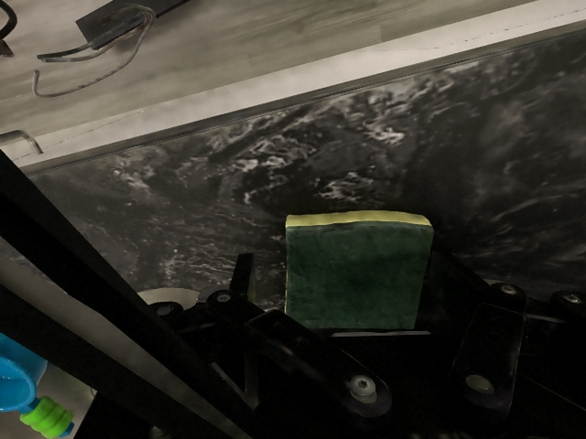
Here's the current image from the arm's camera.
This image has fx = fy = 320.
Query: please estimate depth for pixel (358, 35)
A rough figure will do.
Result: Roughly 0.90m.
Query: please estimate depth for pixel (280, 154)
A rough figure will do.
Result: Roughly 0.17m.
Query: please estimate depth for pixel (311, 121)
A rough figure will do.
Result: Roughly 0.16m.
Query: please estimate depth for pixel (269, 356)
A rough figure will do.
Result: Roughly 0.08m.
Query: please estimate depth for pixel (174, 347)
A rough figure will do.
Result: Roughly 0.05m.
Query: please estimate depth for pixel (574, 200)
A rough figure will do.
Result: Roughly 0.18m.
